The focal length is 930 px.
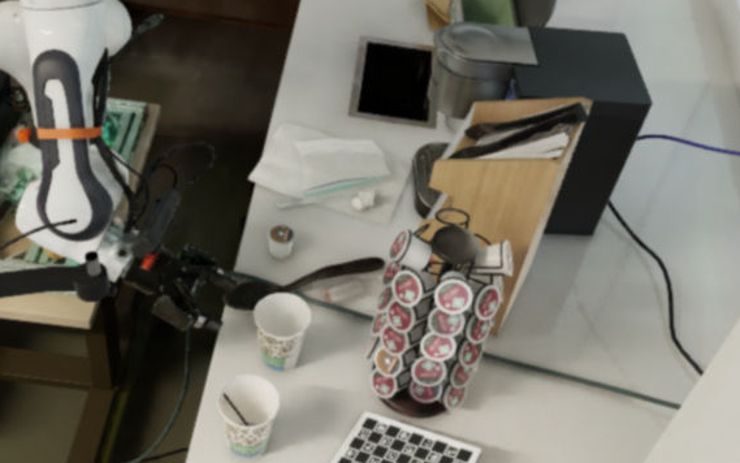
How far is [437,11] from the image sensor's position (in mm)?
2177

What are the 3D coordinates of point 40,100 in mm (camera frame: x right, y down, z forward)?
(-429, -170, 1209)

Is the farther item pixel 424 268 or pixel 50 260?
pixel 50 260

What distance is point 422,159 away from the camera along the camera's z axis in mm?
1806

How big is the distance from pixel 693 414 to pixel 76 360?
1.662 metres

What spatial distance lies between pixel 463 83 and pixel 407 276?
0.477 m

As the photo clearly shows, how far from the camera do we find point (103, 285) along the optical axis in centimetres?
109.3

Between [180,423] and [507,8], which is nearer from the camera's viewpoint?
[507,8]

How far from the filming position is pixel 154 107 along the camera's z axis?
2.055 m

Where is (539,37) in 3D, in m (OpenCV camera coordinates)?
(0.297, -0.341, 1.636)

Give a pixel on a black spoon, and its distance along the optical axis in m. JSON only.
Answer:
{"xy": [242, 298], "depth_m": 1.566}

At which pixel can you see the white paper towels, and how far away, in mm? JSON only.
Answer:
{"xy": [282, 178], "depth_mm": 1780}

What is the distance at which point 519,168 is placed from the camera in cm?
133.0

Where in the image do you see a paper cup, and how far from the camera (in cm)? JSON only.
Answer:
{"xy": [276, 328], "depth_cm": 150.0}

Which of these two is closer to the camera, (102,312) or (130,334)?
(102,312)

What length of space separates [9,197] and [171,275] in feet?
1.551

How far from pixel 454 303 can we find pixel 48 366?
1425 millimetres

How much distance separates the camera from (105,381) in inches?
88.61

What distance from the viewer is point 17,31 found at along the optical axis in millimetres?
1493

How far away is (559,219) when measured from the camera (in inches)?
68.42

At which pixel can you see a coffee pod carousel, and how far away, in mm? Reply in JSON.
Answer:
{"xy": [450, 251], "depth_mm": 1246}
